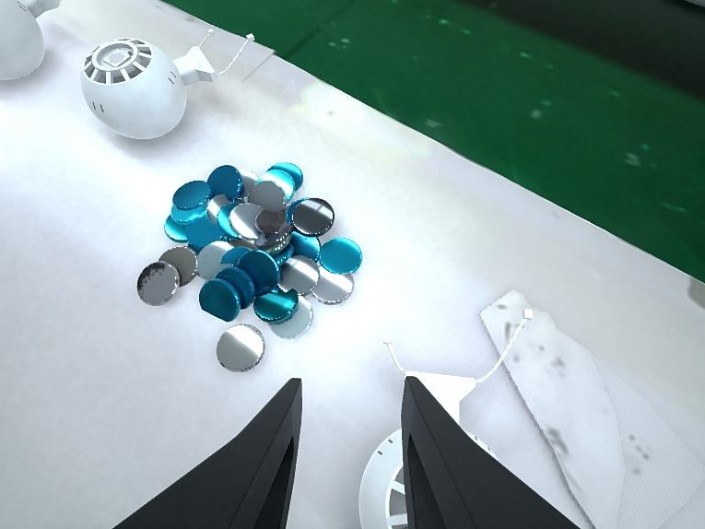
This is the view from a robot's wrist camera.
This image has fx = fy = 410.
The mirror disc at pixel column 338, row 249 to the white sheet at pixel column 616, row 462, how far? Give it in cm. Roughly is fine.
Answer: about 18 centimetres
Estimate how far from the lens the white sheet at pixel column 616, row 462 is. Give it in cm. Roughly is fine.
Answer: about 20 centimetres
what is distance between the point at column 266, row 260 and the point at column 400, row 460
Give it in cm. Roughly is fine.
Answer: about 13 centimetres
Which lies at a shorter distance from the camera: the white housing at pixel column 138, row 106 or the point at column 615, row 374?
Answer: the point at column 615, row 374
